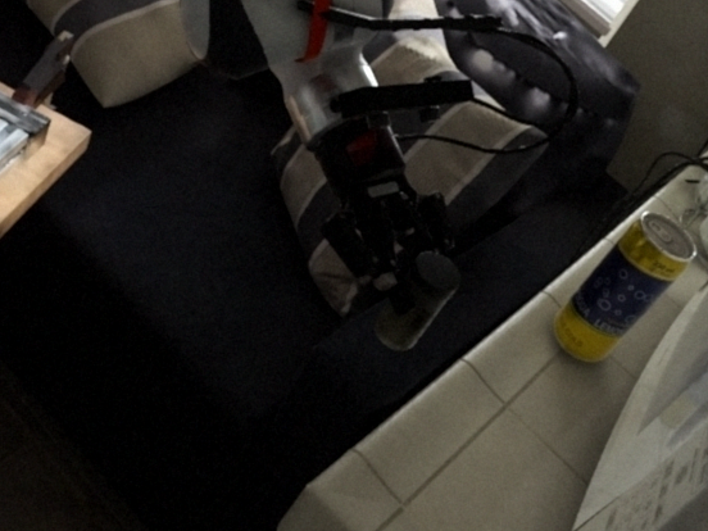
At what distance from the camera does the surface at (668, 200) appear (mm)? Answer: 1170
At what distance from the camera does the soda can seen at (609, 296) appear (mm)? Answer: 842
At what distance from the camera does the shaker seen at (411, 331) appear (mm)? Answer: 888
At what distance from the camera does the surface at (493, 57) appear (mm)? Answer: 1655
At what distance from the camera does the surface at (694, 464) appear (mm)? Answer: 570
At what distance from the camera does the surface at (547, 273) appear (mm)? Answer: 1528
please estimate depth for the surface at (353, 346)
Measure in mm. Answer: 1261
